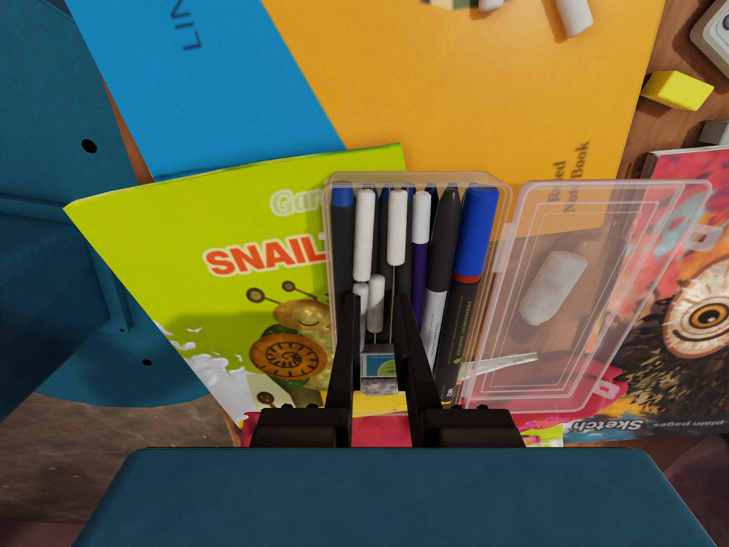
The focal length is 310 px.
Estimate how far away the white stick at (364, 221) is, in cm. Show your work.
Actual size ≈ 4.5 cm
Opposite edges: (361, 281), (366, 188)
Size in pixels = √((366 − 361)² + (281 − 188)²) = 93 px
Depth = focal length × actual size / size in pixels = 310 × 4.5 / 93 = 15.0 cm
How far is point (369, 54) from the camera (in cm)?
13.5
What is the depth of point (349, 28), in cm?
13.1
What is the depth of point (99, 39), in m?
0.133
